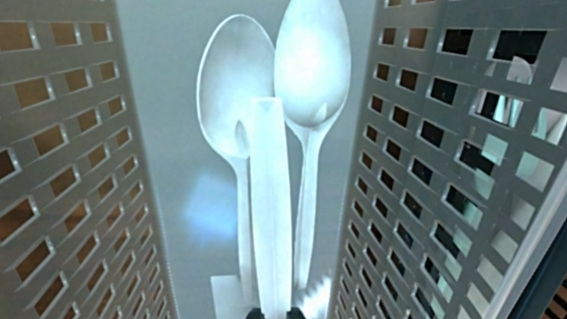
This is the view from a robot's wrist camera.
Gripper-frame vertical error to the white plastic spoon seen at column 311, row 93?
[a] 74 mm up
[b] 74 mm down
a
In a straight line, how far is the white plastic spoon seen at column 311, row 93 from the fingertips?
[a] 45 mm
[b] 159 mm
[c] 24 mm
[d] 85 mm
d
